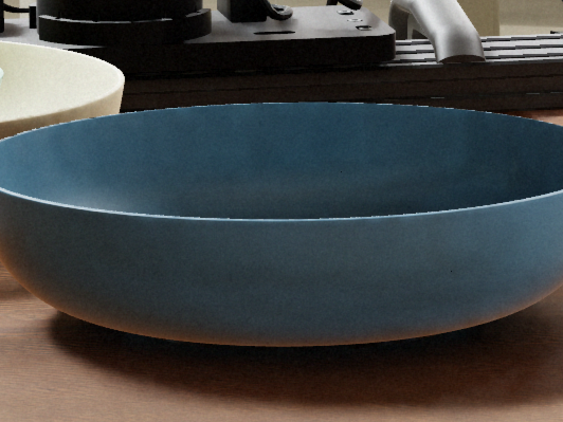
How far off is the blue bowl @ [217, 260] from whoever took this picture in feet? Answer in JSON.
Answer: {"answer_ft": 5.2}
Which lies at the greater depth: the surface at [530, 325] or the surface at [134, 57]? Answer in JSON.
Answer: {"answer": "surface at [134, 57]"}
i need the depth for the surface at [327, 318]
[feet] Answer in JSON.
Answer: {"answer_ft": 5.3}
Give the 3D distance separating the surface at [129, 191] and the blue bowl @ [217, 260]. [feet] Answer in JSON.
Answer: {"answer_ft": 0.6}
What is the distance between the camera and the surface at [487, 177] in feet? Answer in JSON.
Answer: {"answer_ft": 5.8}
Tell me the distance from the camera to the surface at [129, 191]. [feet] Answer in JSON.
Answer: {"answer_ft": 5.8}
